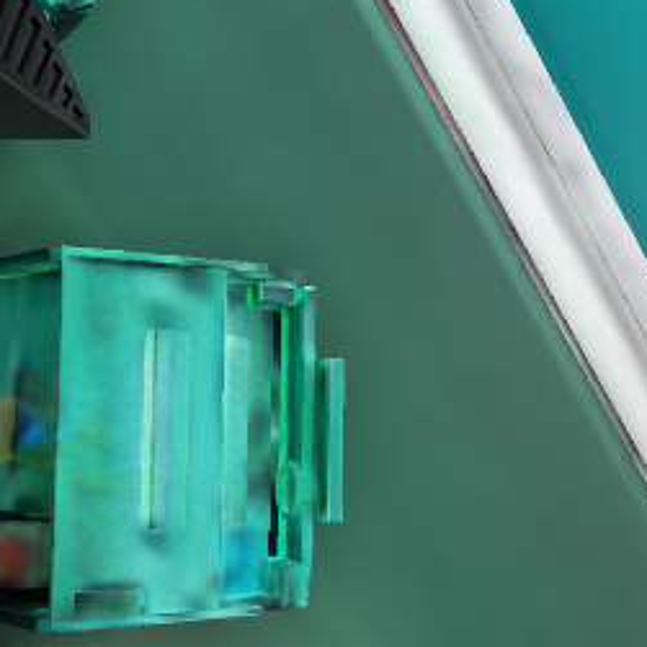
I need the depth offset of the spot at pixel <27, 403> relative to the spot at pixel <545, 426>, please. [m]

-0.079 m.

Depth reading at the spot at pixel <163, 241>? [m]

0.246 m.

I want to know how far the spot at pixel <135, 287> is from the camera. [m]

0.197 m.

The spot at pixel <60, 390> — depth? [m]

0.190 m.

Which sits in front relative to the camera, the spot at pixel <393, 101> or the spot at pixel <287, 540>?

The spot at pixel <287, 540>.

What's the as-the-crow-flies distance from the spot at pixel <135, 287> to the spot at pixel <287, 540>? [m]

0.064 m.

